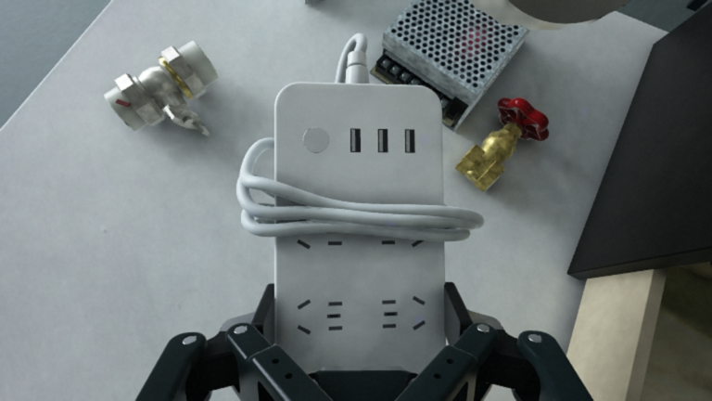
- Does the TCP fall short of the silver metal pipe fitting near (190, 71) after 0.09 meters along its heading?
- Yes
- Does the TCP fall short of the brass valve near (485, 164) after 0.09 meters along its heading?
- Yes
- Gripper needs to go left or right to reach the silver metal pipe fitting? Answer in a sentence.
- The lateral correction needed for the silver metal pipe fitting is to the left.
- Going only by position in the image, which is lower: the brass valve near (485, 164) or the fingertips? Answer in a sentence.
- The fingertips are lower in the image.
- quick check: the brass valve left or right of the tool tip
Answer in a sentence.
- To line up with the brass valve, the gripper must shift right.
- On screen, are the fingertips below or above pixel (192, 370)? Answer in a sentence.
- The fingertips appear above pixel (192, 370) in the photo.
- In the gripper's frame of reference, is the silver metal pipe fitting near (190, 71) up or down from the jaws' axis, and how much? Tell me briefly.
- Move the gripper 0.117 meters up.
